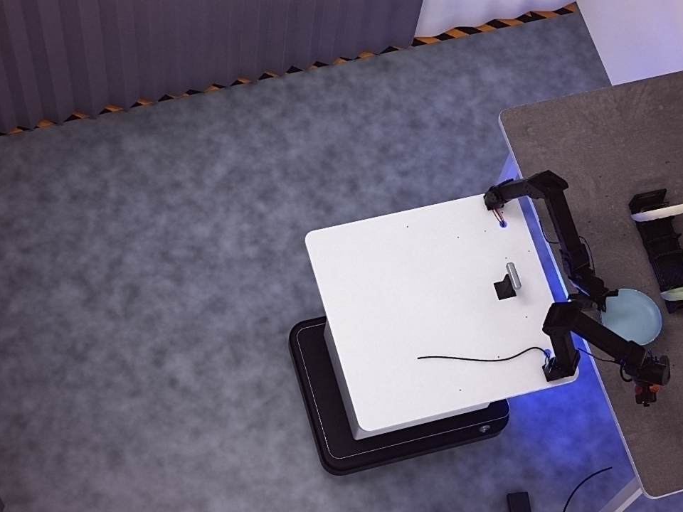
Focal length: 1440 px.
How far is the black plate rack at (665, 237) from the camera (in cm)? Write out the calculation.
Real span ~ 11.7 cm
Edge pixels: (648, 258), (680, 246)
Apparent span = sqrt((680 - 648)**2 + (258 - 246)**2) = 34 px
Distance from the camera = focal length * real span / apparent span = 1440 * 11.7 / 34 = 495.5 cm
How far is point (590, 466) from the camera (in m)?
5.179
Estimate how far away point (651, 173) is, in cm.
481.9
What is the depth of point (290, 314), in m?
5.292
